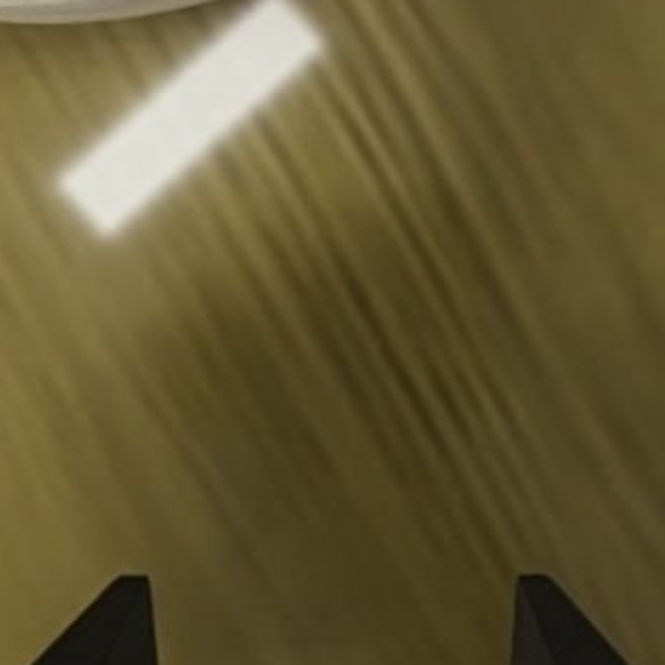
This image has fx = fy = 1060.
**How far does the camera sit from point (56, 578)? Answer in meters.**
0.181 m

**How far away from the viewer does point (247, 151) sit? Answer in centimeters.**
16.2 cm

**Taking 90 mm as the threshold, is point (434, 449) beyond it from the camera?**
yes

